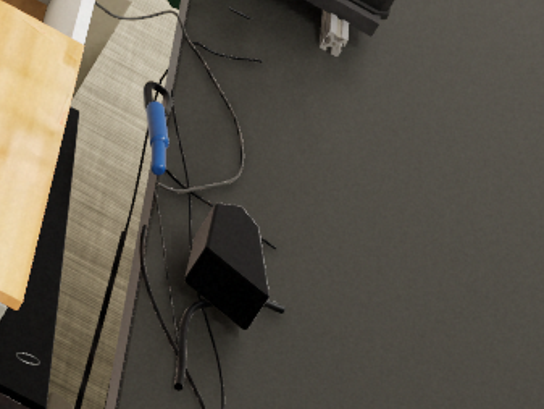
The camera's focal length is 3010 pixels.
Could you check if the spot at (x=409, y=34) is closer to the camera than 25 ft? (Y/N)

Y.

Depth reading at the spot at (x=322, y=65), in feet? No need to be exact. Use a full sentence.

The distance from the camera to the spot at (x=322, y=65) comes out to 12 ft.

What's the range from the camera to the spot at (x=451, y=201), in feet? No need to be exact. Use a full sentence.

The spot at (x=451, y=201) is at a depth of 11 ft.

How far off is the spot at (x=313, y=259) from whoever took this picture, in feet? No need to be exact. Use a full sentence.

The distance from the camera to the spot at (x=313, y=259) is 10 ft.

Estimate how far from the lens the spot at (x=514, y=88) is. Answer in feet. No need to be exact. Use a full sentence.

The spot at (x=514, y=88) is at a depth of 12 ft.

